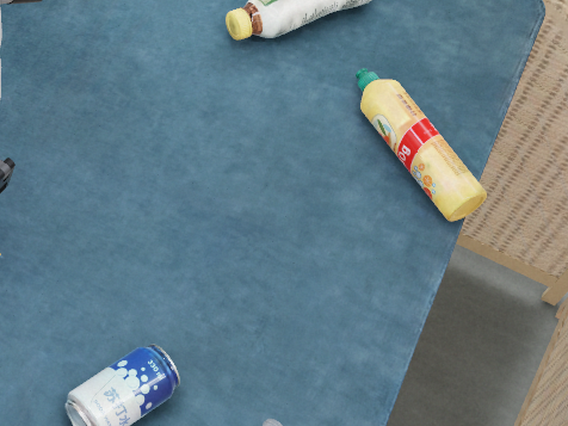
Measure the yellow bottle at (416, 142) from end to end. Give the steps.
Actual size ≈ 21.0 cm
Endpoints: (369, 83), (471, 212)
Apparent size = √((471 − 369)² + (212 − 83)²) = 164 px
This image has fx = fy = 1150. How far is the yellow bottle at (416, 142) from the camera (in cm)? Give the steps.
Distance from the camera = focal length × actual size ÷ apparent size = 1150 × 21.0 ÷ 164 = 147.3 cm
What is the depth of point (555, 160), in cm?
198.1
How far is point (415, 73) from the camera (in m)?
1.580
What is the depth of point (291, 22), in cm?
155.6
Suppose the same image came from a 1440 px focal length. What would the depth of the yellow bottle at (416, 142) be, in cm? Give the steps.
Distance from the camera = focal length × actual size ÷ apparent size = 1440 × 21.0 ÷ 164 = 184.4 cm
